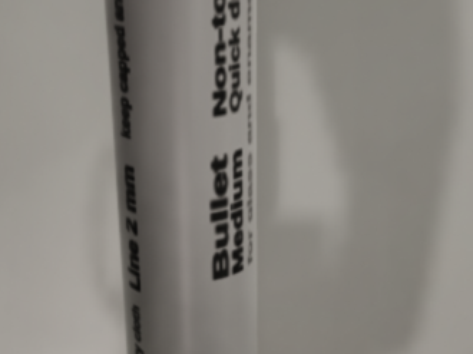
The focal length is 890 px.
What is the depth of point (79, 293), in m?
0.199
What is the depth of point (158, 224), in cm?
9.0
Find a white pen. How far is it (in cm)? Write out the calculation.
Pixel: (208, 142)
Edge pixels: (116, 179), (256, 179)
Apparent size = 256 - 116 = 140 px
Physical size ≈ 1.5 cm
Depth = focal length · physical size / apparent size = 890 · 1.5 / 140 = 9.5 cm
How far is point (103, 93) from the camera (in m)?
0.187
